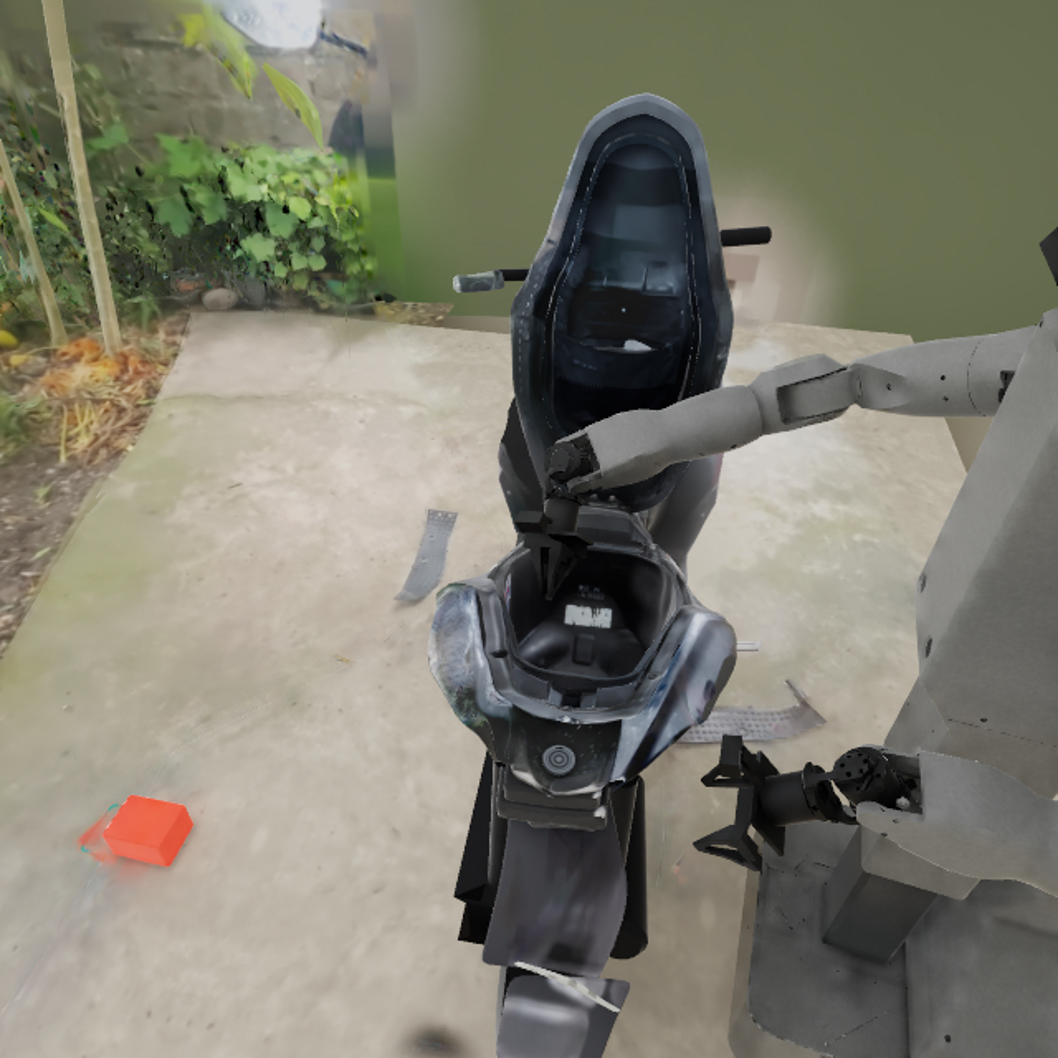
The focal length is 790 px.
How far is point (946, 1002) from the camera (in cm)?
128.7
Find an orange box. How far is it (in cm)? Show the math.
Pixel: (138, 825)
Endpoints: (112, 820), (184, 838)
Span in pixels = sqrt((184 - 112)^2 + (838 - 820)^2) = 74 px
Physical span ≈ 16.5 cm
Depth = focal length * physical span / span in pixels = 790 * 16.5 / 74 = 176.1 cm
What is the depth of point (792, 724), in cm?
215.3
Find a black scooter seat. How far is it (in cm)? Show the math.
Pixel: (589, 268)
Endpoints: (512, 305), (725, 268)
Span in pixels = sqrt((725 - 512)^2 + (305 - 268)^2) = 216 px
Physical span ≈ 40.3 cm
Depth = focal length * physical span / span in pixels = 790 * 40.3 / 216 = 147.4 cm
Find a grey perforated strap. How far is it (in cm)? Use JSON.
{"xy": [430, 576], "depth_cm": 257.8}
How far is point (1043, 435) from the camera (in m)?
0.761
